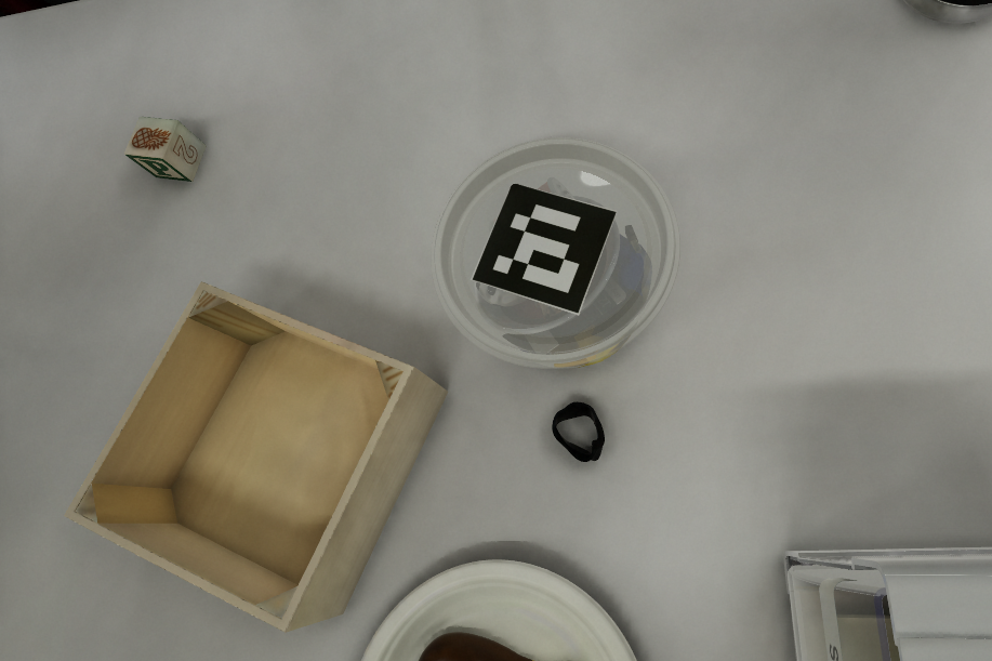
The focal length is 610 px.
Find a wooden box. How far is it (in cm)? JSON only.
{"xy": [314, 464], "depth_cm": 35.4}
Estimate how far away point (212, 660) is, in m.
0.335
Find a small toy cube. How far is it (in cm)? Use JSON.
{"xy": [155, 154], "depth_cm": 39.9}
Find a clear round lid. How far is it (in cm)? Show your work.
Pixel: (563, 287)
Edge pixels: (468, 340), (642, 166)
Span in pixels = √((642 − 468)² + (340 − 166)²) = 246 px
Actual span ≈ 11.9 cm
Distance = focal length × actual span ÷ span in pixels = 610 × 11.9 ÷ 246 = 29.5 cm
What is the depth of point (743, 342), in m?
0.350
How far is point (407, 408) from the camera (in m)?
0.314
